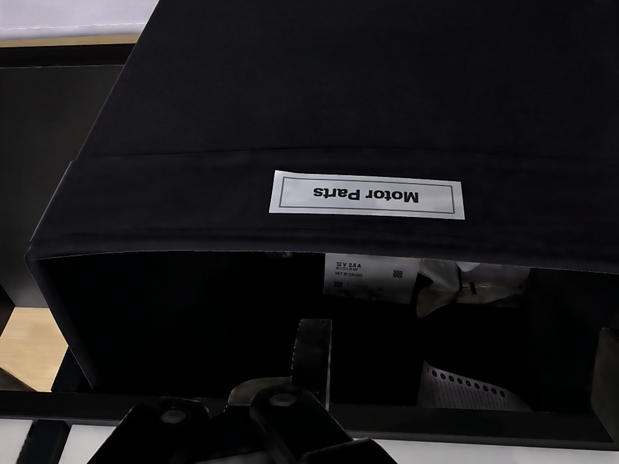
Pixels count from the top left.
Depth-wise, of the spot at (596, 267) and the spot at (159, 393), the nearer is the spot at (596, 267).
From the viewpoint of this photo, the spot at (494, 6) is 16.8 in away.
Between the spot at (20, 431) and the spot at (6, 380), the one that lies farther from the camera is the spot at (6, 380).
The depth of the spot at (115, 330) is 16.1 in.
